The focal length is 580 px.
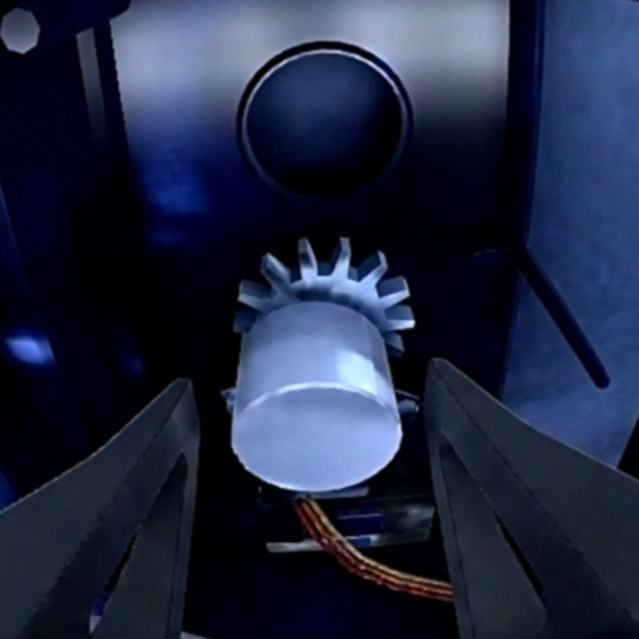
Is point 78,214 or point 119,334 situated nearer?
point 78,214

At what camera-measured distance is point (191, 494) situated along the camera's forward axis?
108 millimetres

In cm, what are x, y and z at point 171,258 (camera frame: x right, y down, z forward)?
(-3.0, -1.2, 11.3)

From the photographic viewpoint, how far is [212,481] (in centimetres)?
12.1

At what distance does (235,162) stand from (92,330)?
4.1 cm

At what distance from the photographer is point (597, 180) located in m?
0.12

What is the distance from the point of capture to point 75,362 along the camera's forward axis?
92 mm

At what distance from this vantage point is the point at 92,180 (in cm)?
9.9

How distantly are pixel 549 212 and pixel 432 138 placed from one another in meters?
0.04

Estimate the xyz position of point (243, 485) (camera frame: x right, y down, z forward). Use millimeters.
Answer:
(-16, 36, 120)

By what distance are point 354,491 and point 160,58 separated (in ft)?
0.29

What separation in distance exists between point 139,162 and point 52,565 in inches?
2.88

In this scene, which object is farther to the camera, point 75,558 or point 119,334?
point 119,334

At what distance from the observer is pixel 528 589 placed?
89mm

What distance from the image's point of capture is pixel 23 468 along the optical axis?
0.286 ft

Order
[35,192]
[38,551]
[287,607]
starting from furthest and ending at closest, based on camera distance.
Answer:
1. [287,607]
2. [35,192]
3. [38,551]

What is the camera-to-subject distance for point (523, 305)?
5.49 inches

